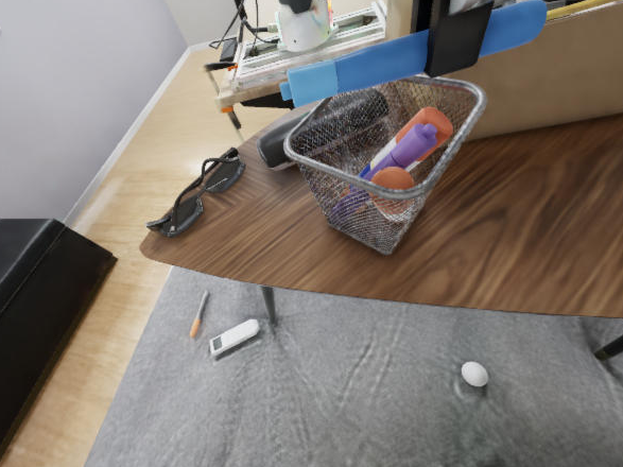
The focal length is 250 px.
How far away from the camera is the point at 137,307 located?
1.277 meters

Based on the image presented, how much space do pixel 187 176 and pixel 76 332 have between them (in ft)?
3.774

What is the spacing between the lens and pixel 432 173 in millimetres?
136

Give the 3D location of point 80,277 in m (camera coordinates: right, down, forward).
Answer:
(-1.257, 0.239, 1.262)

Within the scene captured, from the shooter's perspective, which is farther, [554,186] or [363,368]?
[363,368]

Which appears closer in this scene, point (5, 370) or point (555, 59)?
point (555, 59)

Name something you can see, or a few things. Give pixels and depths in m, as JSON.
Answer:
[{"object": "container", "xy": [333, 172], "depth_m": 0.149}, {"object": "blue pen", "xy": [381, 71], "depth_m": 0.124}, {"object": "yellow pencil", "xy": [560, 11], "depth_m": 0.266}, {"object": "sunglasses", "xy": [167, 225], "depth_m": 0.289}, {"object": "white remote", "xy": [243, 332], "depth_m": 0.667}]

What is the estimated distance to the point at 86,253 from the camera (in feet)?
4.237

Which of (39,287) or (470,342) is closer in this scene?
(470,342)

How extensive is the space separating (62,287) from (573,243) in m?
1.783

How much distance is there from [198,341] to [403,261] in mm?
668

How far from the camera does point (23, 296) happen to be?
40.75 inches

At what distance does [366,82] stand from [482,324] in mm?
658

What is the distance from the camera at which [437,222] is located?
9.53 inches

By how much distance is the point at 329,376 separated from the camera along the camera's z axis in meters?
0.590

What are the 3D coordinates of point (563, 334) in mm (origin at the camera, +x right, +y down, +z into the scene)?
(530, 217, 595)

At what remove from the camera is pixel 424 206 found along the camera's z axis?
9.94 inches

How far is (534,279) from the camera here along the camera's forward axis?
0.207 m
